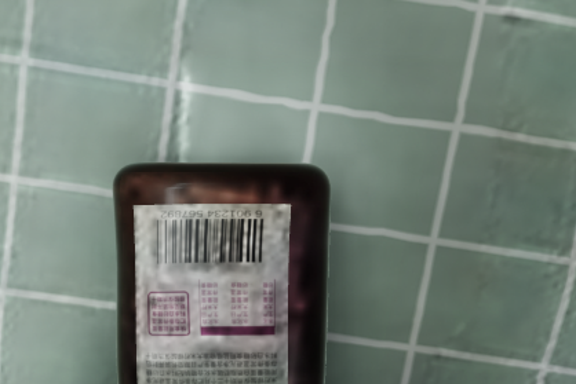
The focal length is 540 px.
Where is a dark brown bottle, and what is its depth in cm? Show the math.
Pixel: (259, 339)
Edge pixels: (116, 328), (326, 328)
Apparent size = 326 - 116 = 210 px
True size ≈ 5.9 cm
Depth = focal length * true size / apparent size = 540 * 5.9 / 210 = 15.2 cm
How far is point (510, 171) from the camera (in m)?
0.182
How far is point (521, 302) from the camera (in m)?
0.187
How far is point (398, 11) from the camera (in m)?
0.175
